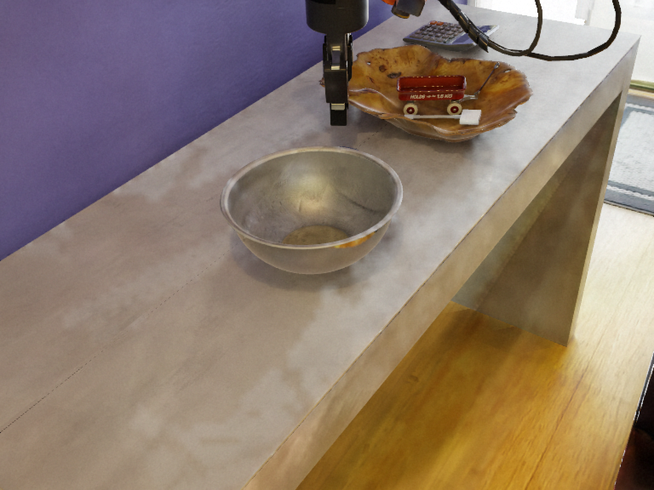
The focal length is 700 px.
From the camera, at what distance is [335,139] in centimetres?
102.2

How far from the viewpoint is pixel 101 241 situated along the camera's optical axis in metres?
0.860

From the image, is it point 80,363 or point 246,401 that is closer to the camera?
point 246,401

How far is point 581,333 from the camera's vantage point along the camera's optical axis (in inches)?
67.73

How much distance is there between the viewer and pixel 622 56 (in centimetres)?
118.9

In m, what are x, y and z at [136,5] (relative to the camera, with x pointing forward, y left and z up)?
(0.899, 0.243, 0.306)

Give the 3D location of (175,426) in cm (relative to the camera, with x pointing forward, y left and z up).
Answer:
(63.3, 13.6, -16.3)

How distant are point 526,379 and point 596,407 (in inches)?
6.23

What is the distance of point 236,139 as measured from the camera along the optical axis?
3.416ft

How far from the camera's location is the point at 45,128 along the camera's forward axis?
2.764 feet

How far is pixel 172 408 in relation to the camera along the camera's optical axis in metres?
0.649

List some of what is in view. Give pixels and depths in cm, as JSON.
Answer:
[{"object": "metal bowl", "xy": [271, 202], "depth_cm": 84.3}, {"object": "red toy wagon", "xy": [440, 83], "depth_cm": 105.3}, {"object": "white cable adapter", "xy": [465, 115], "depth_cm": 100.2}]

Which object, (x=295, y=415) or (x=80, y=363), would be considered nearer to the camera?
(x=295, y=415)

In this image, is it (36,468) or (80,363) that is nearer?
(36,468)

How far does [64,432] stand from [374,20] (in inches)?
41.10

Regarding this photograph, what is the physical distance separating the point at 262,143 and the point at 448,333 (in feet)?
2.964

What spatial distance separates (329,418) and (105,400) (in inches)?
8.39

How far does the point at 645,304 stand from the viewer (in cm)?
178.7
